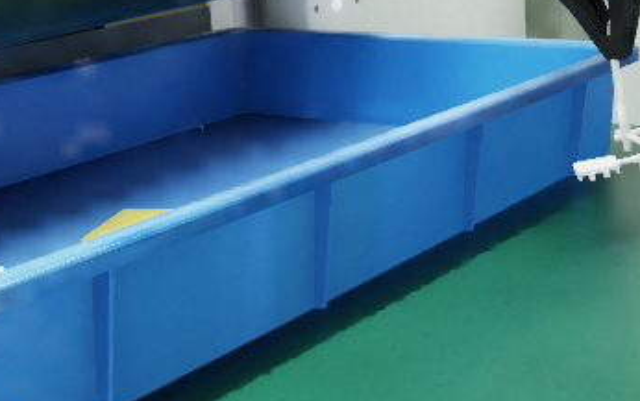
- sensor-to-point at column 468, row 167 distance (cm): 68
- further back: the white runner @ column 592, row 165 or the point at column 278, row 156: point at column 278, row 156
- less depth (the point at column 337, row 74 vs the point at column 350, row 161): point at column 350, row 161
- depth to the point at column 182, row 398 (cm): 52
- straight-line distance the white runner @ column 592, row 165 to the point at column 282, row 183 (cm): 21
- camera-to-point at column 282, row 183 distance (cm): 53
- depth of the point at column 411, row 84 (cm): 94
